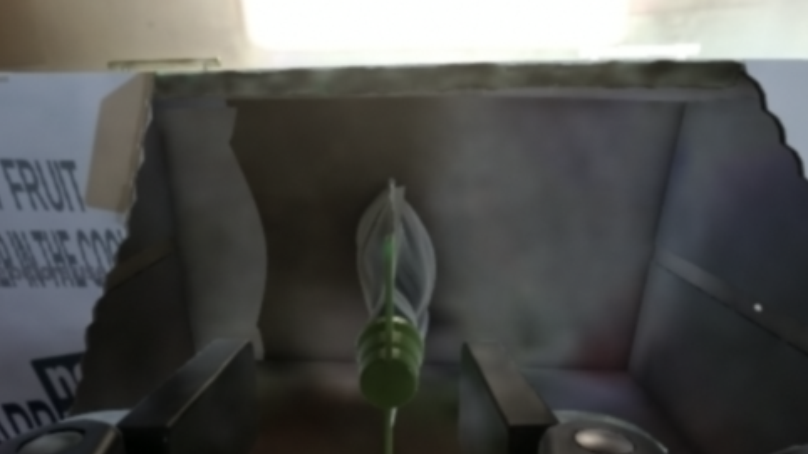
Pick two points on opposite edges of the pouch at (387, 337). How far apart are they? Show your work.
Real span ≈ 1.7 cm
Edges: (357, 337), (424, 337)
Span in pixels = 424 - 357 = 67 px
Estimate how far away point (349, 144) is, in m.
0.211
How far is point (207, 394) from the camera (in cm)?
6.5
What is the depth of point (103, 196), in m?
0.088
